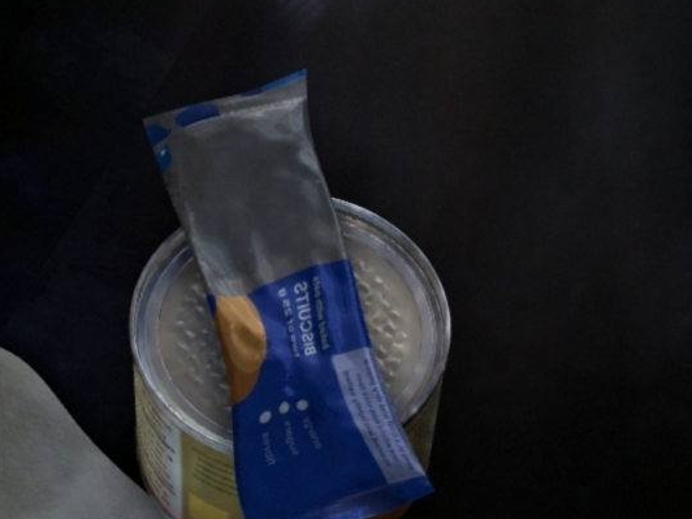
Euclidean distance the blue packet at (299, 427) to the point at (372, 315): 0.05 metres
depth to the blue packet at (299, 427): 0.57 metres
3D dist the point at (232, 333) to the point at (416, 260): 0.06 metres
